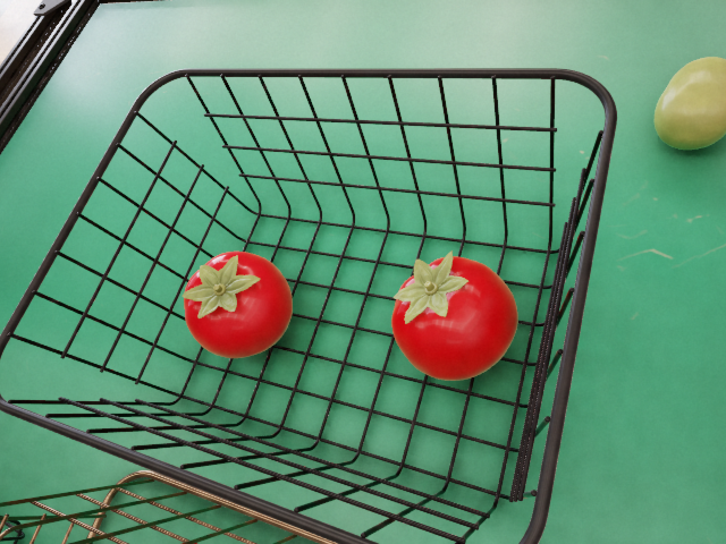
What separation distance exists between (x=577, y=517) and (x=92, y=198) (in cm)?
48.1

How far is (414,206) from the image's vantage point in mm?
391

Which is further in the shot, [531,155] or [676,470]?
[531,155]

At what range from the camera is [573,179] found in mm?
359

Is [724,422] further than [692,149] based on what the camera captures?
No

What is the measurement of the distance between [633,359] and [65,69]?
663 millimetres

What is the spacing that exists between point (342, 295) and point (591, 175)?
0.621ft

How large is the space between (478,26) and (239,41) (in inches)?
9.62

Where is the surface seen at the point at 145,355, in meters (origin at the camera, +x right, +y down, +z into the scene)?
(-0.165, 0.064, 0.413)

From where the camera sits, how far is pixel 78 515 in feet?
0.910

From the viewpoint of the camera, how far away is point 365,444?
0.328 metres

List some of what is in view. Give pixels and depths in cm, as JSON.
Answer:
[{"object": "pale green fruit", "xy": [717, 103], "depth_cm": 30.5}, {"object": "black wire basket", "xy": [307, 521], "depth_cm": 19.6}, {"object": "red tomato", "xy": [469, 322], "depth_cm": 27.1}, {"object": "copper-coloured wire basket", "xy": [170, 482], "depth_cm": 35.4}]

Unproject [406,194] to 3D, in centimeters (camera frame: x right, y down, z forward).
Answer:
(3.3, -5.8, 39.8)

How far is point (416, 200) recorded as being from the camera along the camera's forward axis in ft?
1.290

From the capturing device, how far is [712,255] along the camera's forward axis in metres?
0.308

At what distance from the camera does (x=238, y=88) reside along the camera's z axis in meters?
0.514

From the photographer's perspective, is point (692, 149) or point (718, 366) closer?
point (718, 366)

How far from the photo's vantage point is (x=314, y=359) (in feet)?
1.195
